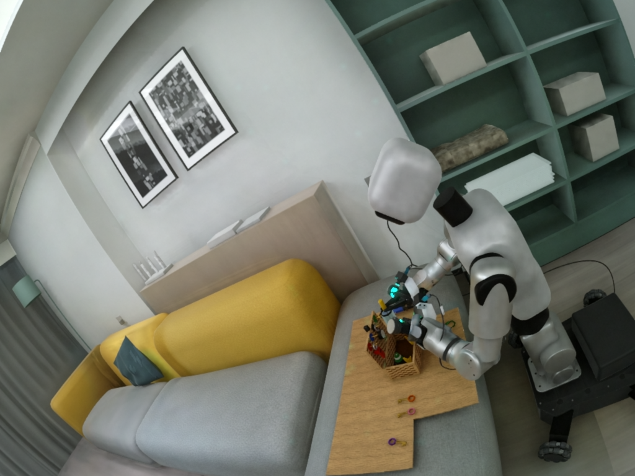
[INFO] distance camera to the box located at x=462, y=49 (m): 1.00
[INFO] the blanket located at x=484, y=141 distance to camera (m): 1.15
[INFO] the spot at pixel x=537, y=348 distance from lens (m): 0.68
